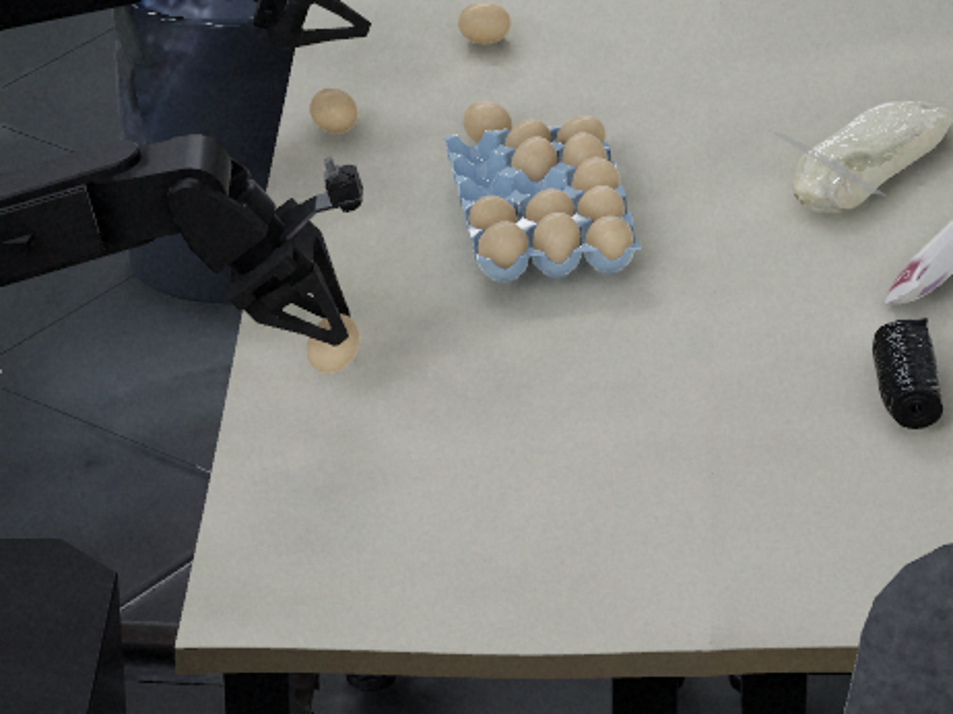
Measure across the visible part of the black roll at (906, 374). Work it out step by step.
True size: about 5.0 cm
Edges: (878, 380), (938, 369)
Size in pixels = sqrt((938 - 878)^2 + (380 - 369)^2) = 61 px
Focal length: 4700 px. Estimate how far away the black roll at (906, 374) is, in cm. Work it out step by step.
Depth = focal length * true size / size in pixels = 4700 * 5.0 / 61 = 385.2 cm
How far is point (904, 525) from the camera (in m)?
3.726
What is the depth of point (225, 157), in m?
3.798
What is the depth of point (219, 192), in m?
3.759
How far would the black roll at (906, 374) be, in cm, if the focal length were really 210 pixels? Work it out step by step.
Depth = focal length * true size / size in pixels = 210 * 5.0 / 61 = 17.2 cm
